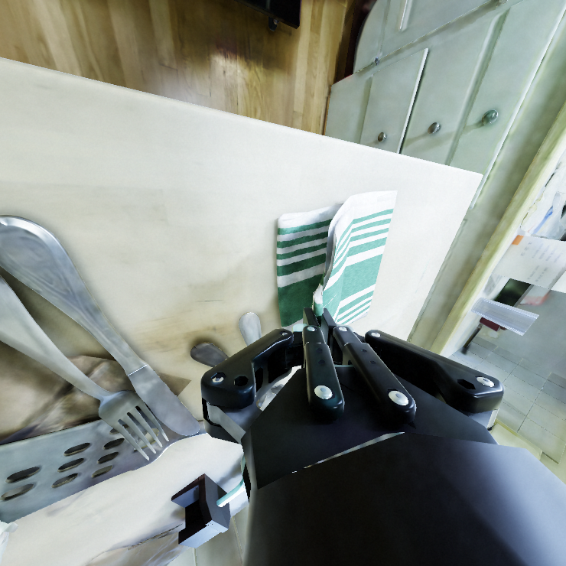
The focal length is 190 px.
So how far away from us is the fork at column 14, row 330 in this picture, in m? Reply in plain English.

The distance from the camera to the fork at column 14, row 330 is 0.10 m.

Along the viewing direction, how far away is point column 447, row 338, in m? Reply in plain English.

The camera is separated from point column 447, row 338 by 0.74 m.

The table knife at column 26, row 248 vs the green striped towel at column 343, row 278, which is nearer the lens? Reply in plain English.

Of the table knife at column 26, row 248 and the green striped towel at column 343, row 278, the one in front from the camera's view is the table knife.

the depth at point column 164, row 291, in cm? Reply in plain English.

The distance between the lens and point column 164, row 291 is 15 cm.

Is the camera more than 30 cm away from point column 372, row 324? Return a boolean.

True

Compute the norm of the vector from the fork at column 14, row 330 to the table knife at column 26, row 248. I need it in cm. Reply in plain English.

The real-world distance between the fork at column 14, row 330 and the table knife at column 26, row 248 is approximately 5 cm.

